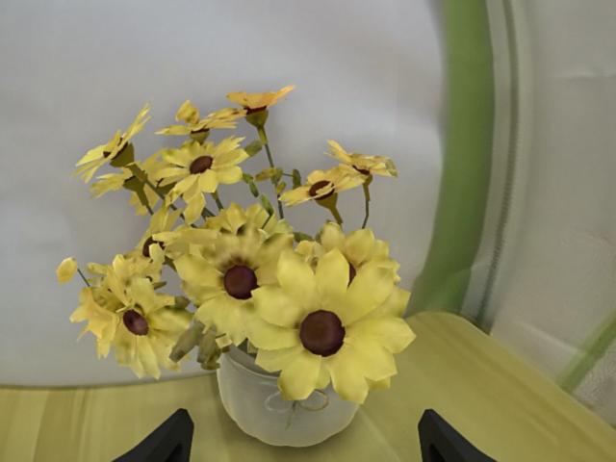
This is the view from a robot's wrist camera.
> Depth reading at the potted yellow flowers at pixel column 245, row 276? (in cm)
Approximately 8.0 cm
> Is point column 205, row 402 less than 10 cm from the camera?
No
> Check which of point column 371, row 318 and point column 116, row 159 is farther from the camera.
Point column 116, row 159
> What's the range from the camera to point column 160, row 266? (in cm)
Approximately 8.6 cm
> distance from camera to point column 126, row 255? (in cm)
Approximately 9.6 cm
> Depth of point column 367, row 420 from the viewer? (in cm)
Approximately 15.3 cm
